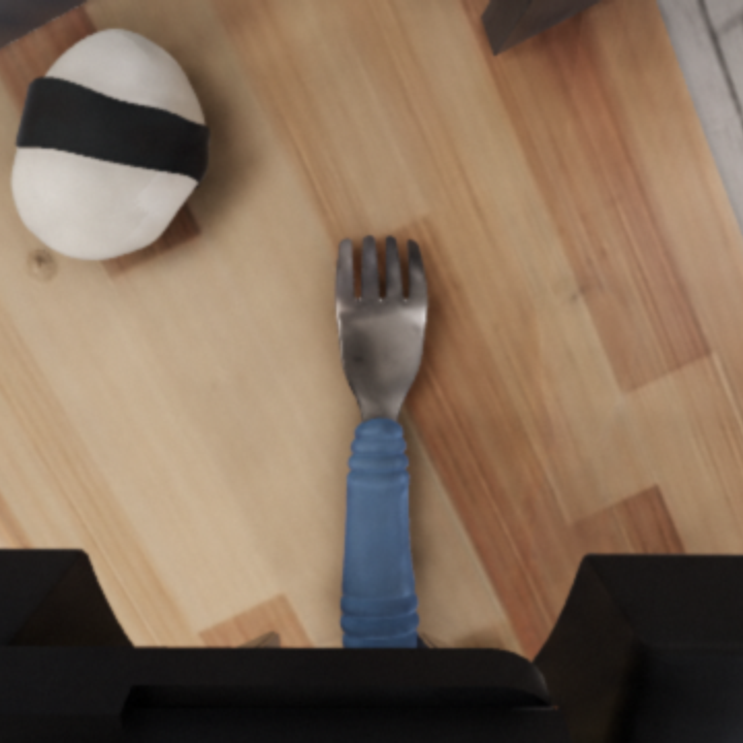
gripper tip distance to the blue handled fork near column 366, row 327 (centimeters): 8.9
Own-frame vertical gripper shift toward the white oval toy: up
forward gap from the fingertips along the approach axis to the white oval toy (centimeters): 2.1
